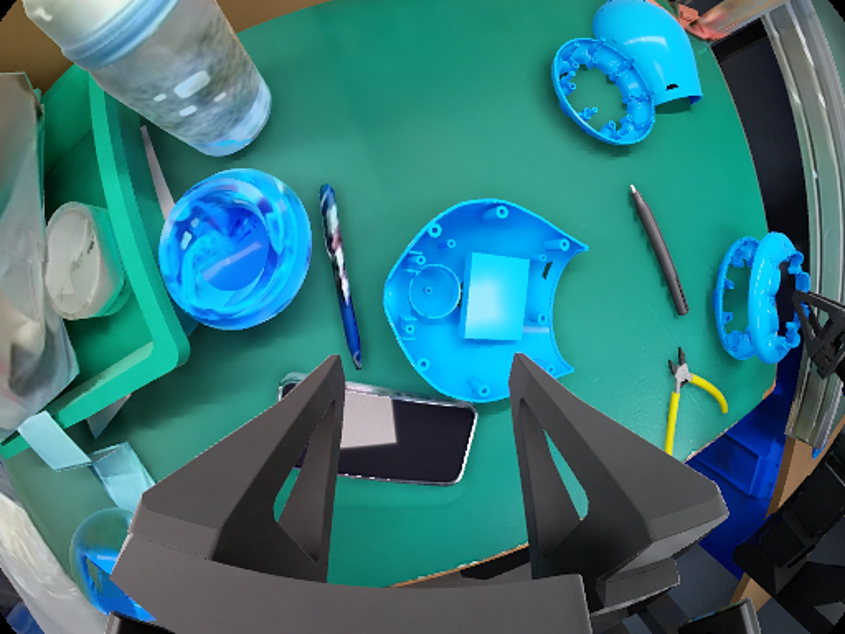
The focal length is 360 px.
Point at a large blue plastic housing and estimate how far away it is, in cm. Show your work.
Position in the image: (494, 331)
Edges: (470, 401), (494, 199)
Span in the image = √((494 - 470)² + (401 - 199)²) = 203 px
Real span ≈ 13.7 cm
Depth = focal length · real span / span in the image = 360 · 13.7 / 203 = 24.3 cm
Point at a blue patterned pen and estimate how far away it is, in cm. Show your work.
Position in the image: (330, 235)
Edges: (324, 185), (355, 367)
Span in the image = √((355 - 324)² + (367 - 185)²) = 185 px
Real span ≈ 14.0 cm
Depth = focal length · real span / span in the image = 360 · 14.0 / 185 = 27.2 cm
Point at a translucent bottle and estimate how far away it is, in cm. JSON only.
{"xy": [182, 98], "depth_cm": 13.5}
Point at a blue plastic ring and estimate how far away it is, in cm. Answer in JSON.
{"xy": [763, 286], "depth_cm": 23.0}
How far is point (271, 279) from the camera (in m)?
0.195
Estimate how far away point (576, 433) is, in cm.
6.4
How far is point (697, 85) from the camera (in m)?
0.234
